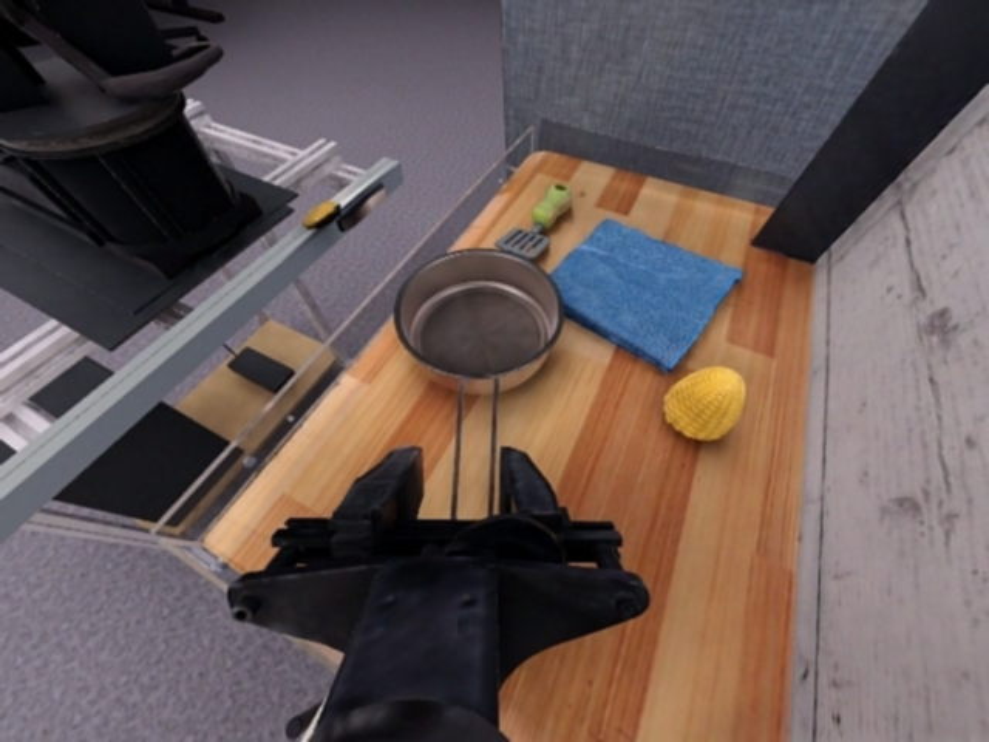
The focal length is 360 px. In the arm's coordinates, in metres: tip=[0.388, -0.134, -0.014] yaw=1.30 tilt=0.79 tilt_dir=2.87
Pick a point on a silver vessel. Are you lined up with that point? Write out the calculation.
Silver vessel: at (472, 345)
Going straight down, the gripper lands at: (467, 491)
Gap right in the picture ≈ 0.000 m
Gap up in the picture ≈ 0.089 m
Picture right, in the arm's axes = (cos(yaw), sin(yaw)) = (cos(1.30), sin(1.30)) = (0.267, 0.964)
Picture up, in the arm's axes = (-sin(yaw), cos(yaw)) = (-0.964, 0.267)
Move = gap right × picture right + gap up × picture up = 0.000 × (0.267, 0.964) + 0.089 × (-0.964, 0.267) = (-0.086, 0.024) m
Goal = tip + move = (0.388, -0.134) + (-0.086, 0.024) = (0.302, -0.110) m
Length of the move = √((-0.086)² + 0.024²) = 0.089 m
Lined up (within 0.02 m)? 0.089 ≥ 0.02, so no
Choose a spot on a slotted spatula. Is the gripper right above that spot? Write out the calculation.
Slotted spatula: at (557, 204)
Going straight down, the gripper lands at: (467, 491)
Gap right in the picture ≈ 0.062 m
Gap up in the picture ≈ 0.212 m
Picture right, in the arm's axes = (cos(yaw), sin(yaw)) = (cos(1.30), sin(1.30)) = (0.267, 0.964)
Picture up, in the arm's axes = (-sin(yaw), cos(yaw)) = (-0.964, 0.267)
Move = gap right × picture right + gap up × picture up = 0.062 × (0.267, 0.964) + 0.212 × (-0.964, 0.267) = (-0.188, 0.116) m
Goal = tip + move = (0.388, -0.134) + (-0.188, 0.116) = (0.200, -0.018) m
Length of the move = √((-0.188)² + 0.116²) = 0.221 m
Lined up (within 0.02 m)? 0.221 ≥ 0.02, so no
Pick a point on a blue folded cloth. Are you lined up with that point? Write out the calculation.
Blue folded cloth: at (655, 292)
Going straight down, the gripper lands at: (467, 491)
Gap right in the picture ≈ 0.123 m
Gap up in the picture ≈ 0.129 m
Picture right, in the arm's axes = (cos(yaw), sin(yaw)) = (cos(1.30), sin(1.30)) = (0.267, 0.964)
Picture up, in the arm's axes = (-sin(yaw), cos(yaw)) = (-0.964, 0.267)
Move = gap right × picture right + gap up × picture up = 0.123 × (0.267, 0.964) + 0.129 × (-0.964, 0.267) = (-0.092, 0.153) m
Goal = tip + move = (0.388, -0.134) + (-0.092, 0.153) = (0.296, 0.019) m
Length of the move = √((-0.092)² + 0.153²) = 0.179 m
Lined up (within 0.02 m)? 0.179 ≥ 0.02, so no
